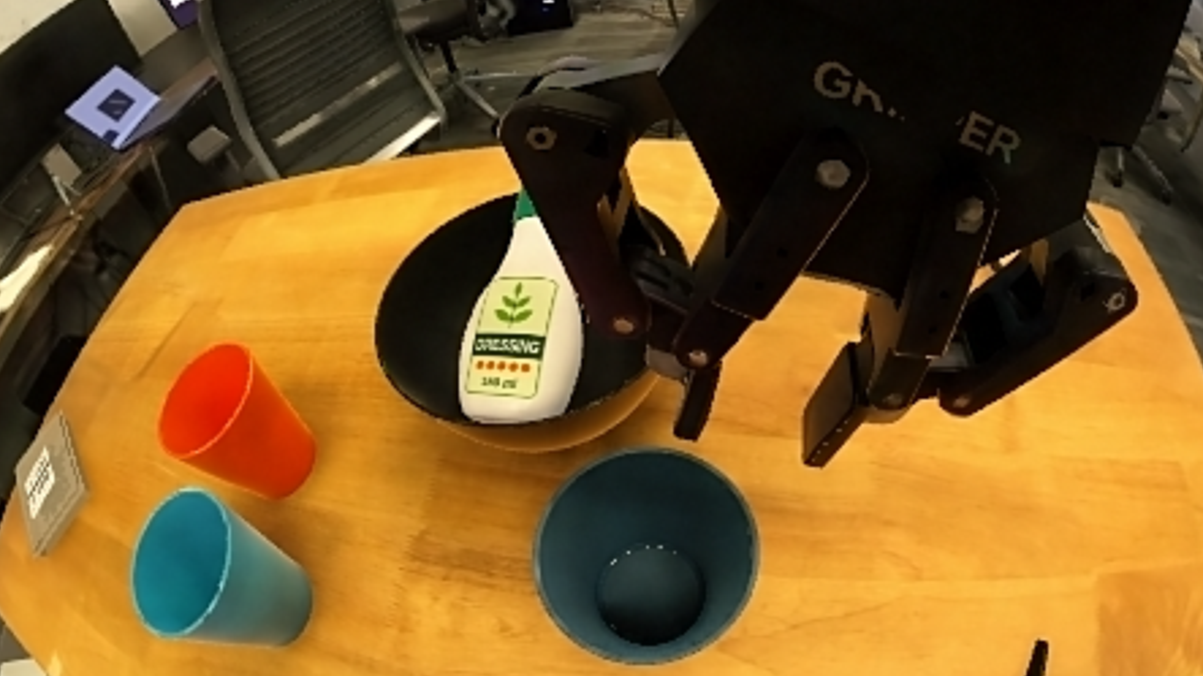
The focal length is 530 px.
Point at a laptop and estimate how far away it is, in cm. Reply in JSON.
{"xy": [115, 93], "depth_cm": 97.0}
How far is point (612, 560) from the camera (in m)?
0.247
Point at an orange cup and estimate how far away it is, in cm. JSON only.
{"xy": [253, 438], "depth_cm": 25.3}
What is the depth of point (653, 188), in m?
0.400
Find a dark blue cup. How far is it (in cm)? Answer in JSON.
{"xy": [617, 585], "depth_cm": 24.1}
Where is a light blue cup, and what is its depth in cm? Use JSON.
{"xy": [196, 571], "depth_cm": 23.8}
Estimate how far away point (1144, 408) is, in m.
0.213
